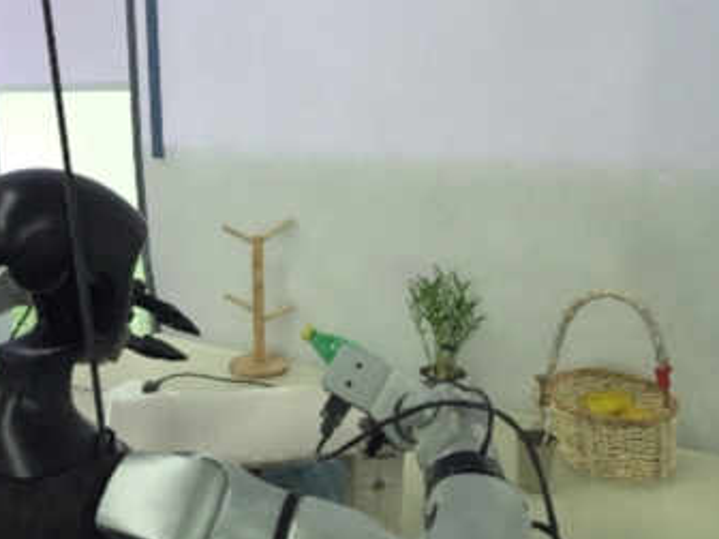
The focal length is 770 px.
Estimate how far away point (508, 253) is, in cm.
125.8
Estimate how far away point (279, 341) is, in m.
1.553
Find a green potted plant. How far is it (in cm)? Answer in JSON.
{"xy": [431, 371], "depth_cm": 128.3}
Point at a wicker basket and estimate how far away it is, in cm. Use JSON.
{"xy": [578, 437], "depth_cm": 105.7}
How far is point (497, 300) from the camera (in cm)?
128.0
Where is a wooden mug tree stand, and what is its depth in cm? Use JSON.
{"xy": [279, 366], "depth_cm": 147.9}
